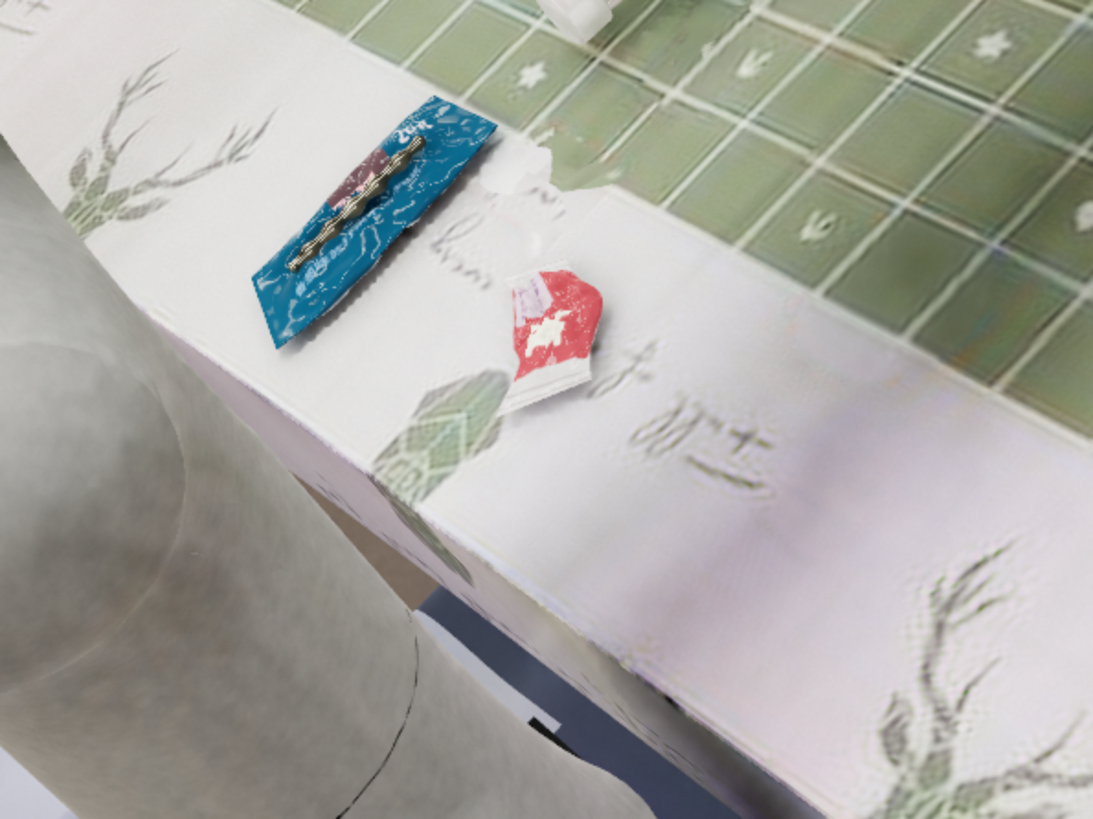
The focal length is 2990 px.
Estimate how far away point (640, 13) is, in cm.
126.6
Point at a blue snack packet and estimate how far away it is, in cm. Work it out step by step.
Location: (342, 265)
Endpoints: (265, 319), (466, 110)
Apparent size = sqrt((466 - 265)^2 + (319 - 110)^2) = 290 px
Physical size: about 12.4 cm
Distance = focal length * physical size / apparent size = 2990 * 12.4 / 290 = 127.8 cm
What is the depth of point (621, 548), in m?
1.067
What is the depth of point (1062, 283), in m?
1.049
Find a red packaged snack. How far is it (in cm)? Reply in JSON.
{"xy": [552, 349], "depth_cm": 113.3}
